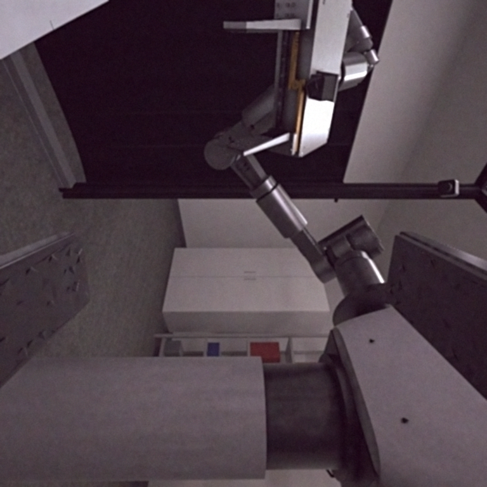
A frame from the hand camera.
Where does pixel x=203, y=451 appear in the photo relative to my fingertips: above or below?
below
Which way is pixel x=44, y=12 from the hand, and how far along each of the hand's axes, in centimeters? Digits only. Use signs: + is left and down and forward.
20.3, -17.7, 28.1
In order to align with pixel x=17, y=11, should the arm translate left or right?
left
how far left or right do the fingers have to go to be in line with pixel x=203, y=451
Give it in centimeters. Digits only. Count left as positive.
4.7
